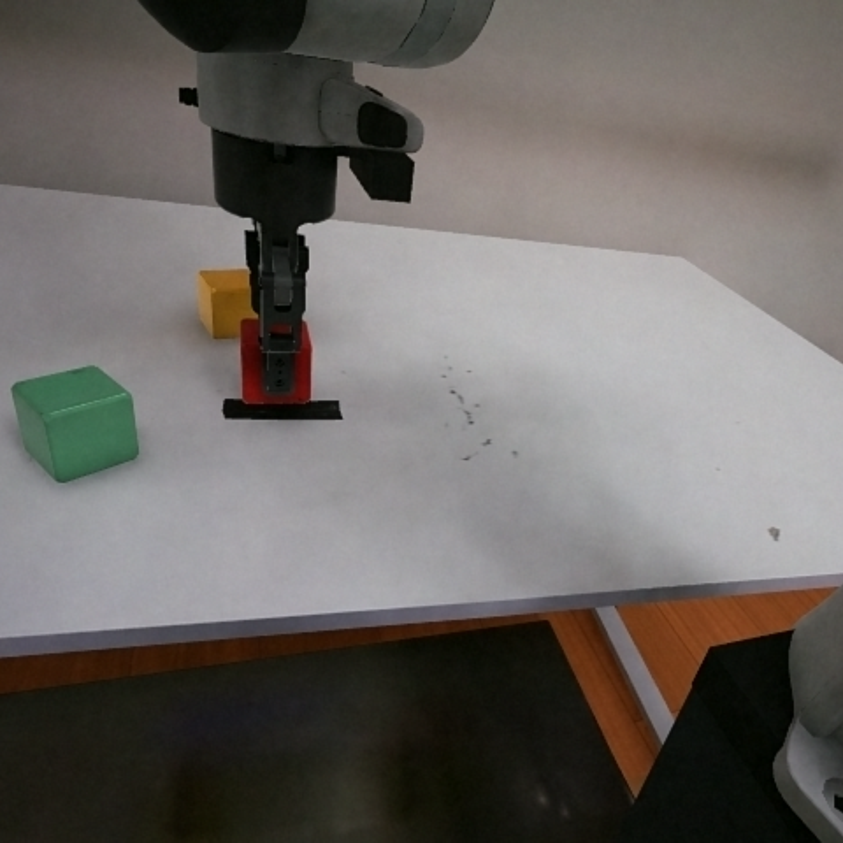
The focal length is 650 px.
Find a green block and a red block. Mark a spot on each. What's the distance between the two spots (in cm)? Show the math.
Green block: pixel (78, 415), depth ≈ 37.2 cm
Red block: pixel (304, 360), depth ≈ 46.3 cm
Difference across the image ≈ 11.0 cm
Depth difference = 46.3 - 37.2 = 9.1 cm
Distance = √(difference across the image² + depth difference²) = √(11.0² + 9.1²) = 14.3 cm
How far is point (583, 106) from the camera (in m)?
0.97
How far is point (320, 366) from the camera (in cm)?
56.7
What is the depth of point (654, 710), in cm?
120.7
